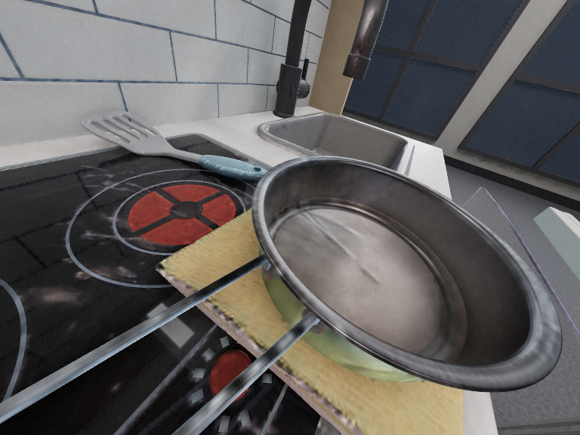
**From the spatula at pixel 149,146, how far is the spot at 396,405?
(A) 19.3 cm
(B) 11.8 cm**
A

**I'd like to know which is nearer the camera: the spot at 343,15 or the spatula at pixel 149,146.
(A) the spot at 343,15
(B) the spatula at pixel 149,146**
B

**Has the spot at 174,331 got more than 2.8 cm of space between it and the camera?
(A) No
(B) Yes**
B

**How far from the camera would you say the spot at 3,62 is?
(A) 7.5 cm
(B) 11.0 cm**
B

